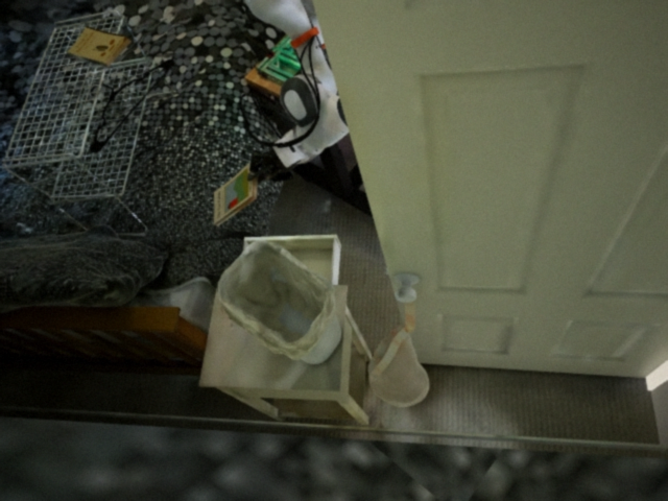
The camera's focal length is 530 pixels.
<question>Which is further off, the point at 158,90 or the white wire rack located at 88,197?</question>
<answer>the point at 158,90</answer>
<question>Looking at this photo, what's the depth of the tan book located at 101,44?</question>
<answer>1.55 m</answer>
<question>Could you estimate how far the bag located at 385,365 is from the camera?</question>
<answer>1.58 m</answer>
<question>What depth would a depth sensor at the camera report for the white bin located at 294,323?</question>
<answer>1.49 m</answer>
